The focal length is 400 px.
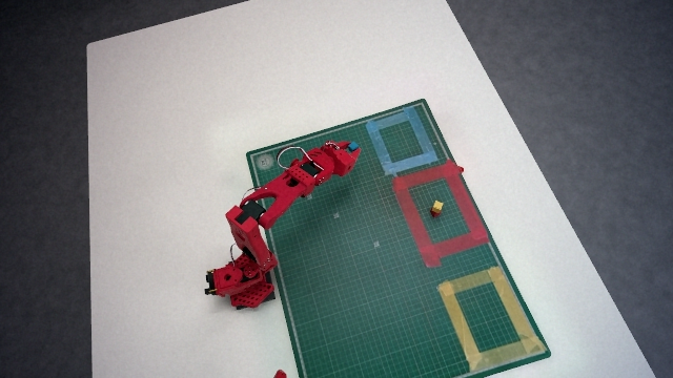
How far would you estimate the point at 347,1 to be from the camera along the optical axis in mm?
1122

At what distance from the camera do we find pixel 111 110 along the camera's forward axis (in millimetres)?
1033

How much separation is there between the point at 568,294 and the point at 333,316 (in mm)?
452

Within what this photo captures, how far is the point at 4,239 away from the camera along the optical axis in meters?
1.742

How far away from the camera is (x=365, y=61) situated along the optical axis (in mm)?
1031

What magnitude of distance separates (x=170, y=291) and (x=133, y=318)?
89mm

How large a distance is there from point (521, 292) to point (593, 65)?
62.05 inches

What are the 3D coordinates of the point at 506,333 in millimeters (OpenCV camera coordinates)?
(316, 269, 743)

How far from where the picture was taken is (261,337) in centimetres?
77.8

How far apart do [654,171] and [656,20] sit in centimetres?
84.6

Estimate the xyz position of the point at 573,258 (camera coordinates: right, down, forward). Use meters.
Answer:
(0.470, 0.139, 0.790)

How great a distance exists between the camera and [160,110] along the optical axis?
3.349 ft

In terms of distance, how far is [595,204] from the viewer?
1593 mm

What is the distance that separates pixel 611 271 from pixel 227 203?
1.425 meters

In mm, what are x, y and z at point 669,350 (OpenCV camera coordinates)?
(1141, 553, 1367)

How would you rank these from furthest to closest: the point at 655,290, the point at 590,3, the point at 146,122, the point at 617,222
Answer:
the point at 590,3, the point at 617,222, the point at 655,290, the point at 146,122

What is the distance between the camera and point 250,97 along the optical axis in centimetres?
101.5

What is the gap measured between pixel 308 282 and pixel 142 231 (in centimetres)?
39.6

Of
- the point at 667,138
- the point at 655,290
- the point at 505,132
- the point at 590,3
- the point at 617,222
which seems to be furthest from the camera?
the point at 590,3

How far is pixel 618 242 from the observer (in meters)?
1.526

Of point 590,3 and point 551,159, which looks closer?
point 551,159

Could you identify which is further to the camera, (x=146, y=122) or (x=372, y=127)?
(x=146, y=122)
